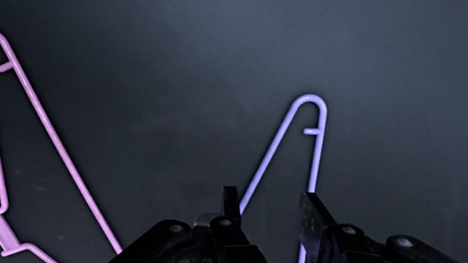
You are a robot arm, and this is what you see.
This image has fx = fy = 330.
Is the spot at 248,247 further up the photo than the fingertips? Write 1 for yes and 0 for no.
0.
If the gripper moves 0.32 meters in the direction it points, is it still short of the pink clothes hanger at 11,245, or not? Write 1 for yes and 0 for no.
0
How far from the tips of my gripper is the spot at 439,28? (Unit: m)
Estimated at 0.295 meters.
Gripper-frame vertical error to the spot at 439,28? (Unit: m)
Move 0.096 meters up.
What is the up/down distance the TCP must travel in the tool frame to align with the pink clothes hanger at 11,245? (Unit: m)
0.138 meters down.
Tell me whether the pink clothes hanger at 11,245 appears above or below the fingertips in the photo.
The pink clothes hanger at 11,245 appears below the fingertips in the photo.
